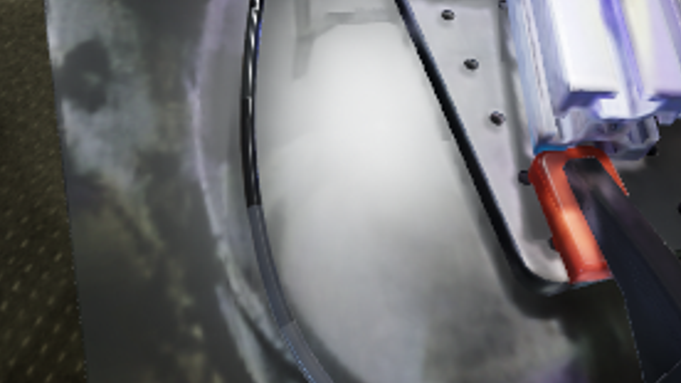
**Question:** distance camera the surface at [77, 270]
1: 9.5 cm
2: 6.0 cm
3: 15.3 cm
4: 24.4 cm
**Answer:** 4

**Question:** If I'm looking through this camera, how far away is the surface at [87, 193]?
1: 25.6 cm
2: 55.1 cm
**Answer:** 1

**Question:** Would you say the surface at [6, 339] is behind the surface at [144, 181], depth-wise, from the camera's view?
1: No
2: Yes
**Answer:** 2

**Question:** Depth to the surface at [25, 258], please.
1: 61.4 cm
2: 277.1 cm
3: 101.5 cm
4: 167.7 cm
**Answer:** 3

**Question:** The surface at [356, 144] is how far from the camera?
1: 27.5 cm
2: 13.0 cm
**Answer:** 1

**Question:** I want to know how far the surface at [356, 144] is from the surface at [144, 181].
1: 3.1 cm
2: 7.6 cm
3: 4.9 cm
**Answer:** 2

